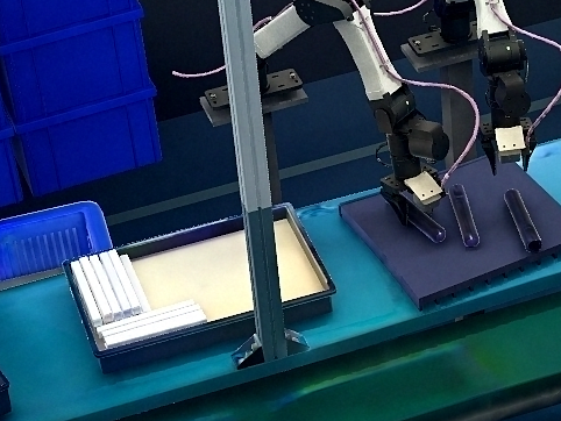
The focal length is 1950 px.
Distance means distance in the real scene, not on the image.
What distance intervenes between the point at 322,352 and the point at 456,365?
258mm

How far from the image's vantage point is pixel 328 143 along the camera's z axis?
5680mm

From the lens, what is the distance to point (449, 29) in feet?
13.576

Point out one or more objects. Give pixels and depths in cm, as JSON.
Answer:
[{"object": "dark blue tray", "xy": [134, 350], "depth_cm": 369.9}, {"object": "white rod", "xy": [99, 293], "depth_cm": 380.9}, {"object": "dark purple tube", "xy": [518, 205], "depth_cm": 390.8}]

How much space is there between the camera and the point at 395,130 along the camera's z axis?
12.518 feet

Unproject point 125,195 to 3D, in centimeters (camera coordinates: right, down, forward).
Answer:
(-44.4, -4.2, 557.1)

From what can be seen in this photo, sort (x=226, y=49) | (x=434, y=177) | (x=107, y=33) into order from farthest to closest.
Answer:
(x=107, y=33) → (x=434, y=177) → (x=226, y=49)

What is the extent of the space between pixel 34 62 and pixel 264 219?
6.543 feet

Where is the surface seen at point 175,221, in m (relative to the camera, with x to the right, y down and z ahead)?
(-0.295, 0.031, 5.449)

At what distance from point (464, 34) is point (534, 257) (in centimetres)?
57.7

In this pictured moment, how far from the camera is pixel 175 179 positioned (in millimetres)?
5611

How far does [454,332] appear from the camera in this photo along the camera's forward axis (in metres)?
3.814

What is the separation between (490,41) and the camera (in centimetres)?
375.6

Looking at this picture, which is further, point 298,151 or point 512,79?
point 298,151

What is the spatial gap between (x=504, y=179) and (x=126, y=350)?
896 mm

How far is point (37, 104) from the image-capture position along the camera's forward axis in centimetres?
543.9

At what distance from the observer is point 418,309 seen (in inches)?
148.62

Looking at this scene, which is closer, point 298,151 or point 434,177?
point 434,177
